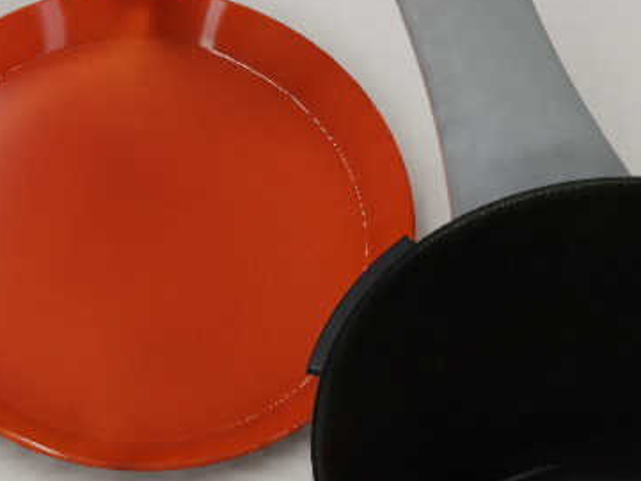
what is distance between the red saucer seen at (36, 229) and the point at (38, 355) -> 1.0 in
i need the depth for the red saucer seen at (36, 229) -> 30.8 in
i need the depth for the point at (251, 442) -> 29.7 in
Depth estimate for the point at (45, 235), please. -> 30.7 in
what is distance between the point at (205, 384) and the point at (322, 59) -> 2.7 in
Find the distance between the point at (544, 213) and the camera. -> 27.7 in
